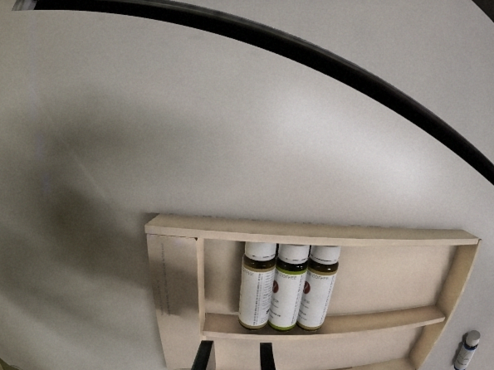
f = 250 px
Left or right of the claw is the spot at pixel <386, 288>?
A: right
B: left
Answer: A
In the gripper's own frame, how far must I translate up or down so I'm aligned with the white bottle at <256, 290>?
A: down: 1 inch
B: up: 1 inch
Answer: B
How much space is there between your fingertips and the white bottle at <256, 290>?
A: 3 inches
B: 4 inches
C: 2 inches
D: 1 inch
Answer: C
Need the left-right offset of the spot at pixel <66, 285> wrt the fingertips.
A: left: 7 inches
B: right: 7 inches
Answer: A
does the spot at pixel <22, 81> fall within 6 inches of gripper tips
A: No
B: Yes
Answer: A
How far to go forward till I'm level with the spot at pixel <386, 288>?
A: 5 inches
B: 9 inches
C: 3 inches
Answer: C
